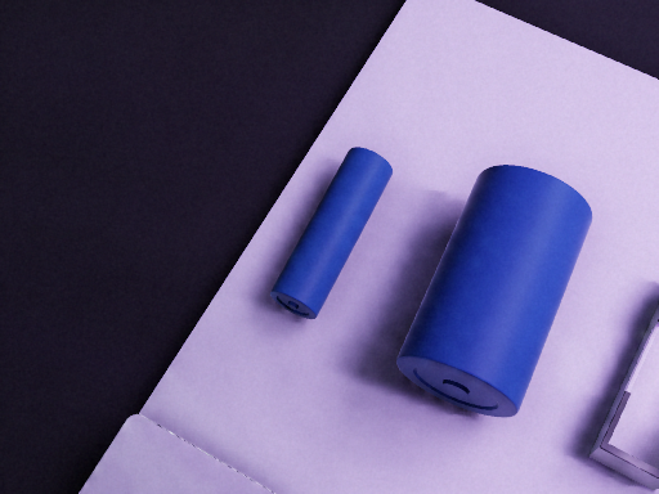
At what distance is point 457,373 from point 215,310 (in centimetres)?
7.5

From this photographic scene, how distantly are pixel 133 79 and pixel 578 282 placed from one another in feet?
0.50

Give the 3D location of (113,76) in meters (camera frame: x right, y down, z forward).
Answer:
(-0.070, -0.055, 0.304)

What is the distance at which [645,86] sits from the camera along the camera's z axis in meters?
0.29

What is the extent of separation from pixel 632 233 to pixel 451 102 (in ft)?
0.22

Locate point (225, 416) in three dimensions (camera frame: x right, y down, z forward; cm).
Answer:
(-2.8, 4.6, 25.3)

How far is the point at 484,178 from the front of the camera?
0.25m

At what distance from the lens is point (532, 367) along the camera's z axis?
23.3 cm

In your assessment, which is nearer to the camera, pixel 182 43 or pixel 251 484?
pixel 251 484

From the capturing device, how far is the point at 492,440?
0.815 feet

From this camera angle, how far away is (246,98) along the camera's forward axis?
0.981 ft

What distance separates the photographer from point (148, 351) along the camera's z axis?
267mm

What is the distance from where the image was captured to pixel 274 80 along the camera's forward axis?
0.30 meters

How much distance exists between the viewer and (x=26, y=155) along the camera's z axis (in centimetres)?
29.4

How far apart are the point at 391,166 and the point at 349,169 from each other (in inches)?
0.81

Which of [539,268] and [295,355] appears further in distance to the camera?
[295,355]

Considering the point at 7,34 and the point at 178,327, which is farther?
the point at 7,34
